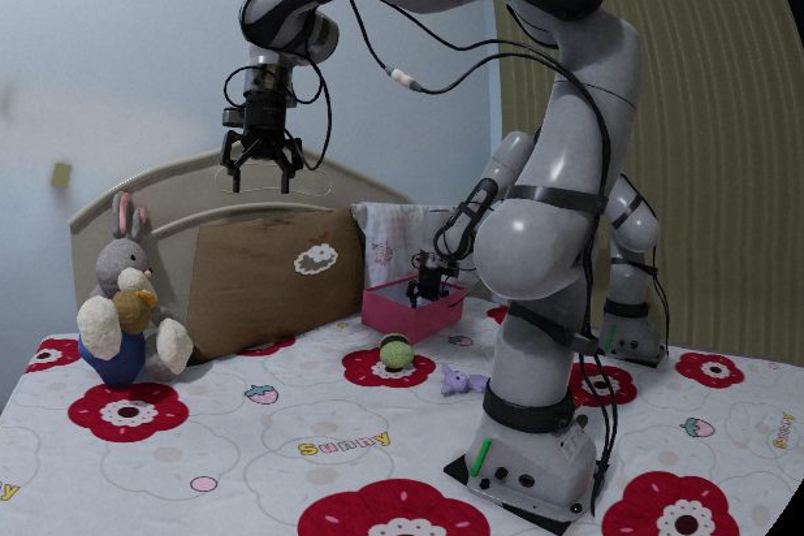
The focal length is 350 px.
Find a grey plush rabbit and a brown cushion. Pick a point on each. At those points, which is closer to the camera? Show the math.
Grey plush rabbit: pixel (128, 280), depth ≈ 60.0 cm
Brown cushion: pixel (273, 302), depth ≈ 88.4 cm
Comparison: 60.0 < 88.4
Answer: grey plush rabbit
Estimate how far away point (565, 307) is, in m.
0.379
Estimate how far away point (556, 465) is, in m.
0.310
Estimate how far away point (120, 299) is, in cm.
53.2
